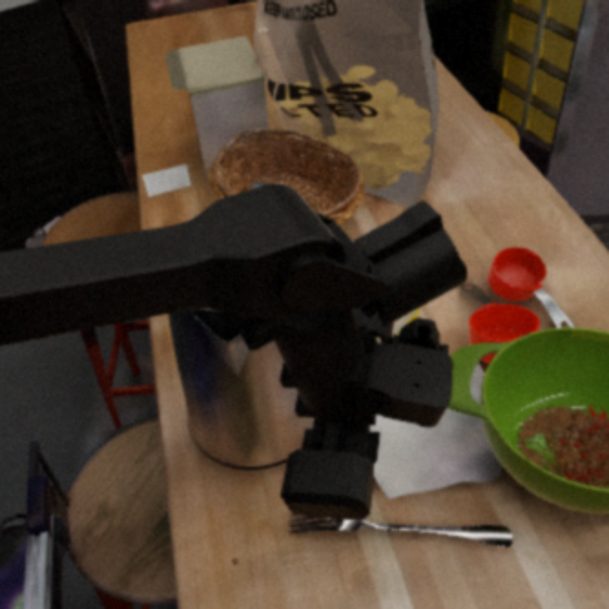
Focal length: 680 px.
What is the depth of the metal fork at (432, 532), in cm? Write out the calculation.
True size ~ 20.3 cm
Opposite edges: (290, 525), (511, 536)
Size in the image = sqrt((511 - 290)**2 + (536 - 525)**2) = 221 px
Distance = focal length * true size / size in the image = 680 * 20.3 / 221 = 62.5 cm
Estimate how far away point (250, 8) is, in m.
1.600
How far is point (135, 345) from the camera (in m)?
2.235
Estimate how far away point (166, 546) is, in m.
1.003
